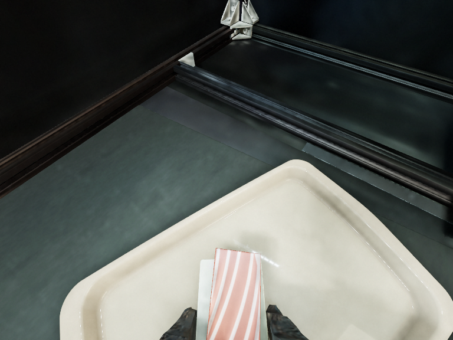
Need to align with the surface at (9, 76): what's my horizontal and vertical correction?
0.183 meters left / 0.141 meters up
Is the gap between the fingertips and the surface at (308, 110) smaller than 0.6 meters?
Yes
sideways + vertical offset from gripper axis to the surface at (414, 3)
0.236 meters right / 0.250 meters up
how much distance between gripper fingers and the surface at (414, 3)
0.400 meters
